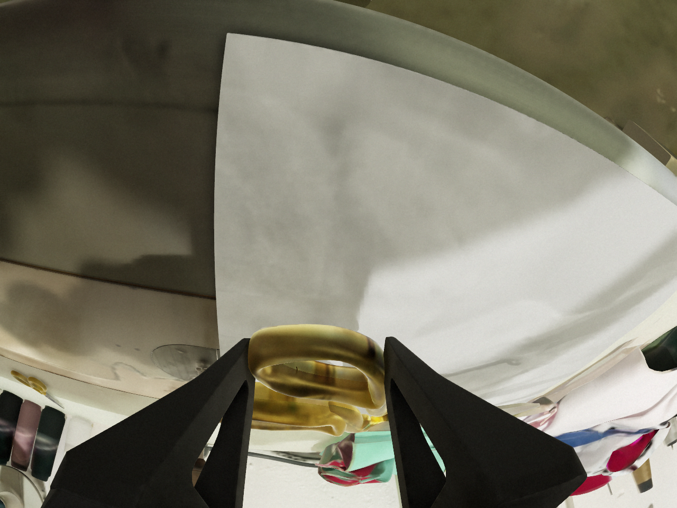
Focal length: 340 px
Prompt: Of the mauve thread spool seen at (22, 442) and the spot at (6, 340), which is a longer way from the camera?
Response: the mauve thread spool seen at (22, 442)

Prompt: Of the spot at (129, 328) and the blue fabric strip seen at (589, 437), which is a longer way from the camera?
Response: the blue fabric strip seen at (589, 437)

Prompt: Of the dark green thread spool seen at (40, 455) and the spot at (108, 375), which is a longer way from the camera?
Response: the dark green thread spool seen at (40, 455)

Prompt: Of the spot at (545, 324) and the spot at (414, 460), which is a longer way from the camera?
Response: the spot at (545, 324)

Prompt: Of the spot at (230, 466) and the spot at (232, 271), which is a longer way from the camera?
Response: the spot at (232, 271)

